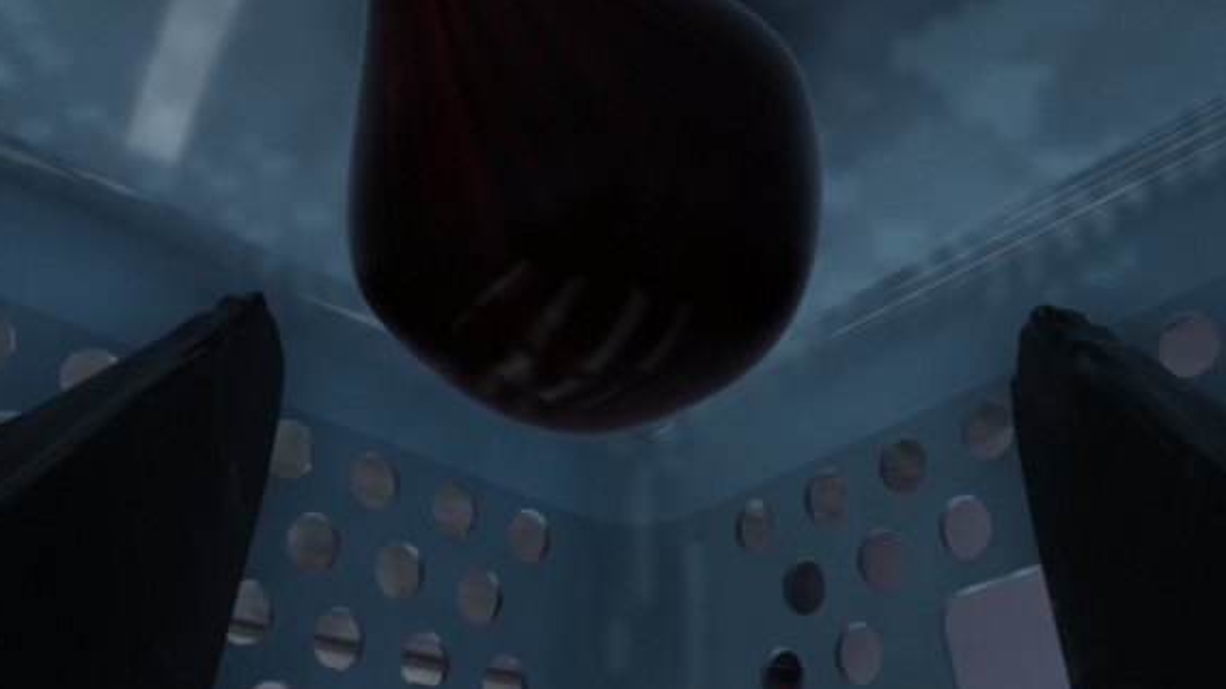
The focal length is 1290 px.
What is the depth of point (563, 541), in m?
0.209
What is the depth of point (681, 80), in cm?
10.9
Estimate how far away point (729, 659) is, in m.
0.198
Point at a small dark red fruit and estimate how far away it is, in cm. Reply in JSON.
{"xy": [613, 132], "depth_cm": 10.7}
